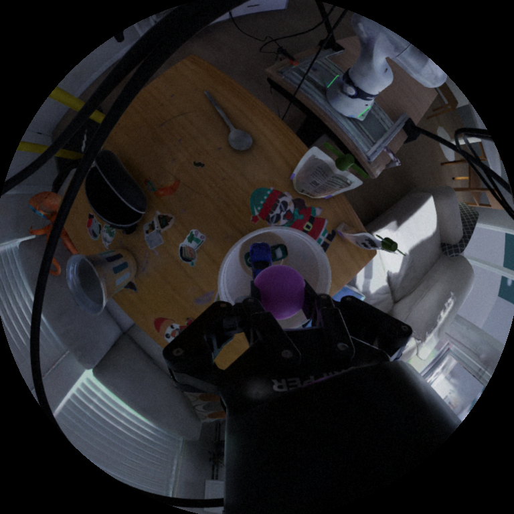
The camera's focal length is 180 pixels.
How far forward is the silver spoon, measured from the fingertips along where the gripper points?
Options: 147 mm | 80 mm | 43 mm
147 mm
Up or down, and how much, to bring the fingers in line with the silver spoon in the wrist camera picture?
Options: down: 195 mm | up: 195 mm
up: 195 mm
Would you need to slide right to line up with the silver spoon?
Options: No | Yes
No
Which way, up or down in its own camera frame, should the end effector shift to point directly at the drink pouch at (311,176)?
Options: down | up
up
